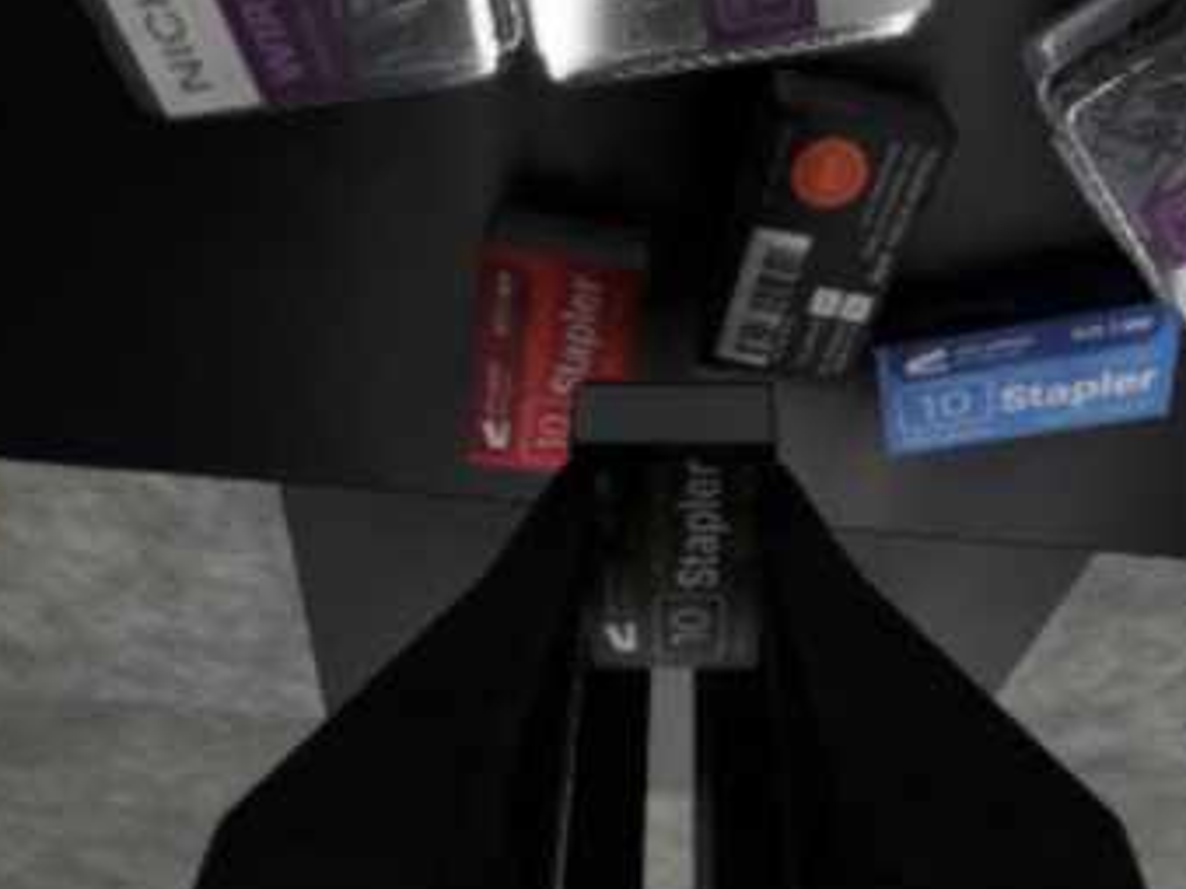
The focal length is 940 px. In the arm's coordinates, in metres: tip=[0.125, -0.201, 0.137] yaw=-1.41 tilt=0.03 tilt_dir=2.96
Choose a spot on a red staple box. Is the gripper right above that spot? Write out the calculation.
Red staple box: pixel (561, 292)
Going straight down, the gripper lands at: (677, 328)
Error right in the picture ~ -0.019 m
Error up in the picture ~ 0.018 m
Picture right, in the arm's axes = (cos(yaw), sin(yaw)) = (cos(-1.41), sin(-1.41)) = (0.160, -0.987)
Picture up, in the arm's axes = (-sin(yaw), cos(yaw)) = (0.987, 0.160)
Move = error right * picture right + error up * picture up = -0.019 * (0.160, -0.987) + 0.018 * (0.987, 0.160) = (0.015, 0.022) m
Goal = tip + move = (0.125, -0.201) + (0.015, 0.022) = (0.140, -0.179) m
Length of the move = sqrt(0.015**2 + 0.022**2) = 0.027 m
Lined up (within 0.02 m)? 0.027 >= 0.02, so no
